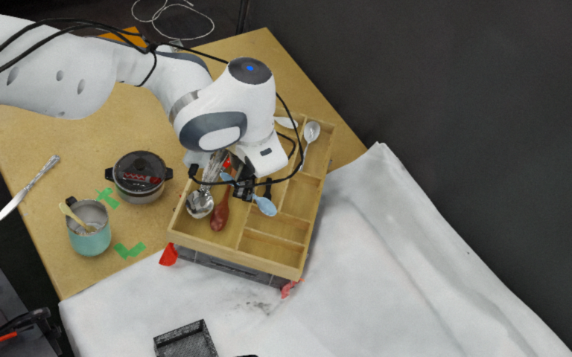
**Question:** What's the camera's distance to the black mesh basket located at column 177, row 338, in m? Roughly is fine.
**Answer:** 1.2 meters

**Question:** depth check: the blue plastic utensil located at column 264, row 204 vs the grey pot located at column 139, row 200, which is farther
**Answer:** the grey pot

**Question:** Distance between the serving spoon located at column 195, row 204 and the butter knife located at column 18, row 200 please
Give it in m. Roughly is fine.
**Answer:** 0.4 meters

**Question:** How much is the distance from the yellow plastic utensil located at column 62, row 205 to the spot at column 114, row 352, in m? Roughly is fine.
**Answer:** 0.3 meters

**Question:** What distance separates the pot lid located at column 144, row 163 from the camera, in m? Roughly is fine.
**Answer:** 1.3 meters

